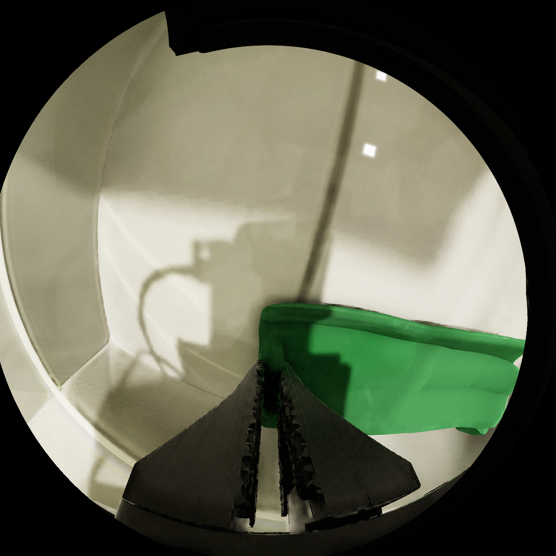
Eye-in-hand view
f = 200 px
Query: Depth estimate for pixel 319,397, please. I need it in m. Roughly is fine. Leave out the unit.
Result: 0.09
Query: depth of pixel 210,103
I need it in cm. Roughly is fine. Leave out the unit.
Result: 7
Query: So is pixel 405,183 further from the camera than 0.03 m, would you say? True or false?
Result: true
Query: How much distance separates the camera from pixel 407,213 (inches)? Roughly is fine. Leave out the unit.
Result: 3
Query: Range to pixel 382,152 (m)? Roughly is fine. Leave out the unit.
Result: 0.07
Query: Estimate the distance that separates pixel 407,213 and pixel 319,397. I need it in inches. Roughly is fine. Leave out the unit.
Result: 4
